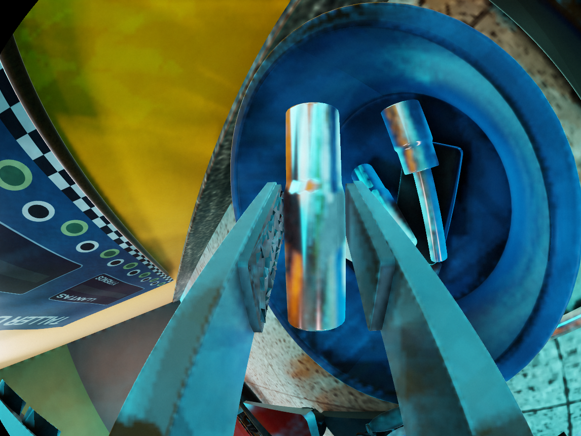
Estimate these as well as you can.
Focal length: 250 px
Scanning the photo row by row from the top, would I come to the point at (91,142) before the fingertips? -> yes
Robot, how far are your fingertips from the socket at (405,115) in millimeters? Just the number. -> 83
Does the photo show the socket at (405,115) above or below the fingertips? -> above
